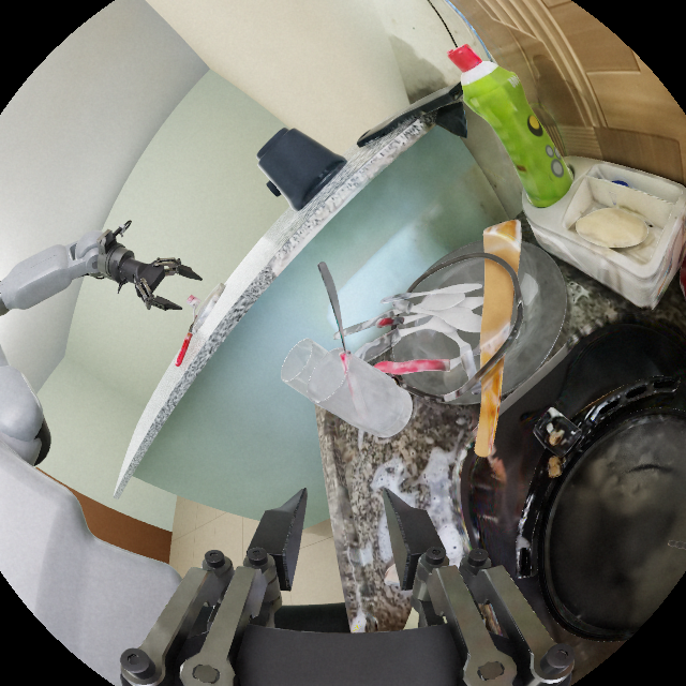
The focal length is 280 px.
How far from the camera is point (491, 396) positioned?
0.232 metres

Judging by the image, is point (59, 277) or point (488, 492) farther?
point (59, 277)

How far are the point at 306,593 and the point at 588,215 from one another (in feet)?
6.061

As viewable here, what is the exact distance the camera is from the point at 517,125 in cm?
19.0

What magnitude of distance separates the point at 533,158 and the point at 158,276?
64.0cm

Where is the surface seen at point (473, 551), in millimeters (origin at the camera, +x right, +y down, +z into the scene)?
(39, 63, 63)

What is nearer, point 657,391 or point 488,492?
point 657,391

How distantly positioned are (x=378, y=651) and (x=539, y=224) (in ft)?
1.266

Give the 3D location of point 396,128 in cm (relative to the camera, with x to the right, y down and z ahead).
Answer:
(8.8, -35.6, 37.1)

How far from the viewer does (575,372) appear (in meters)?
0.258

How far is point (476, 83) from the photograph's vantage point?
0.170m

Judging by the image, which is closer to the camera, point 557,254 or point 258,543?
point 258,543

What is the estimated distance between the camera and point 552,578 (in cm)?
15.5

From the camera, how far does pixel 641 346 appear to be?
19.0 cm

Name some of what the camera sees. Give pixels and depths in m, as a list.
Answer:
- spoon (474,319): 0.318 m
- red handled kitchen knife (329,279): 0.250 m
- frosted glass (345,399): 0.278 m

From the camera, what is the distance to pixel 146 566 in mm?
221

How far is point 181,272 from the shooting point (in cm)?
52.0

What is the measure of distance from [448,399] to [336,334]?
0.764ft
